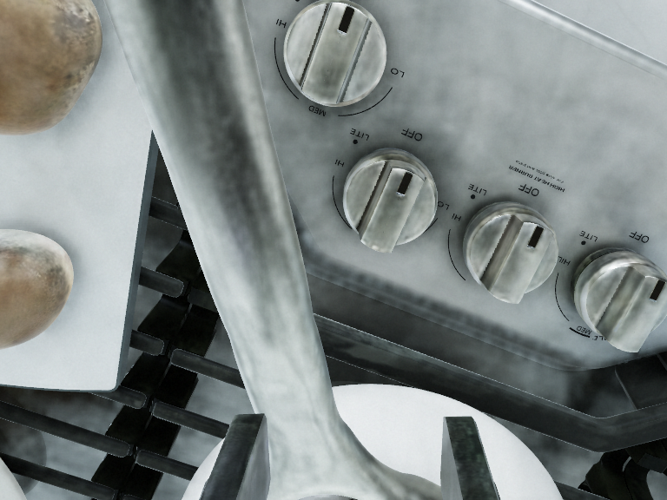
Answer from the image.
Depth estimate for the mushroom near column 14, row 292, please. [cm] Answer: 22.7 centimeters
Find the distance between the hob grate near column 664, row 401 and the camera. [cm] Answer: 29.7 centimeters
How far away from the viewer does pixel column 278, row 317 sit? [cm] Answer: 14.8 centimeters
How much more distant than pixel column 274, row 286 is pixel column 186, row 428? [cm] Answer: 24.8 centimeters
Roughly how far is the hob grate near column 664, row 401 from the mushroom near column 14, row 292 in the actual scene? [cm] Answer: 30.8 centimeters
between the stove knob near column 503, row 230 and pixel column 505, row 497 which is further from camera Answer: the stove knob near column 503, row 230
What depth does the camera see pixel column 535, row 243 at? [cm] Answer: 24.8 centimeters
